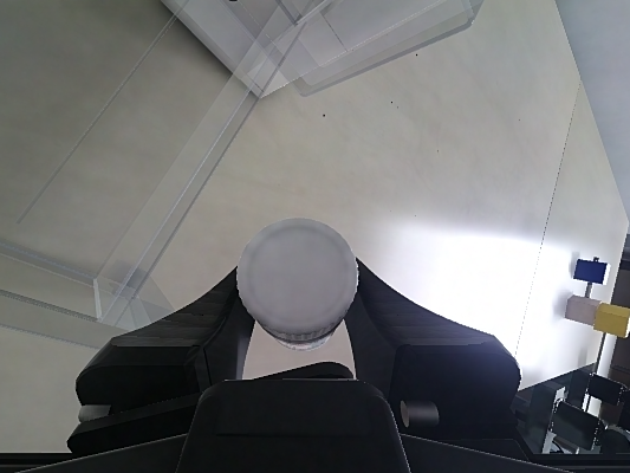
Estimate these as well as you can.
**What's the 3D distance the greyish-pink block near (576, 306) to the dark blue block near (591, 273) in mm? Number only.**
102

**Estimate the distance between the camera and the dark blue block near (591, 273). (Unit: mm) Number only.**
853

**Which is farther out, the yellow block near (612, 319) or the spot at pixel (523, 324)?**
yellow block near (612, 319)

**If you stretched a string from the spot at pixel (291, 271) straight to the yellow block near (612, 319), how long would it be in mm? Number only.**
1093

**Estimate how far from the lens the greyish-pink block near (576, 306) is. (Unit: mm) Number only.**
862

